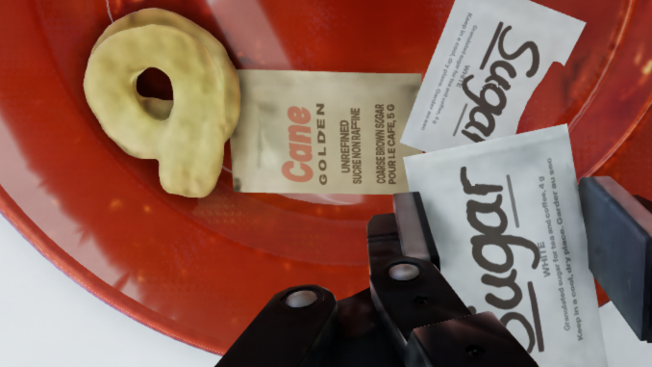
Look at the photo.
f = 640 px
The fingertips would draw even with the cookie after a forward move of 0.034 meters.
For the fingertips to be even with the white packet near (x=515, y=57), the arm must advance 0.050 meters.
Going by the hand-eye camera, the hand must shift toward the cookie up.
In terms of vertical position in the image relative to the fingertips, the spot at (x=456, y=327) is further down.
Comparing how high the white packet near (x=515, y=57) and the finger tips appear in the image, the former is higher.
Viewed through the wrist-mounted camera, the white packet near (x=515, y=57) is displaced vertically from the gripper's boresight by 0.033 meters up.
